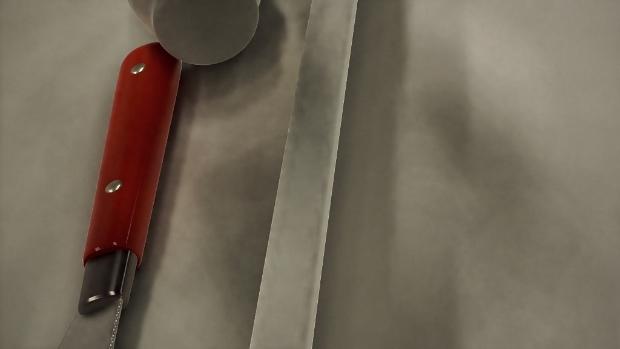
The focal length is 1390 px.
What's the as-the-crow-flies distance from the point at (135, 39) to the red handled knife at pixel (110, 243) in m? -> 0.109
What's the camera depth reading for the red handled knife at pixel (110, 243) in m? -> 0.317
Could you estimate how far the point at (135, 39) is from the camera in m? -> 0.411
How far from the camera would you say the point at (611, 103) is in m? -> 0.308
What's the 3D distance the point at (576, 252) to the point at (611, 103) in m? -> 0.047
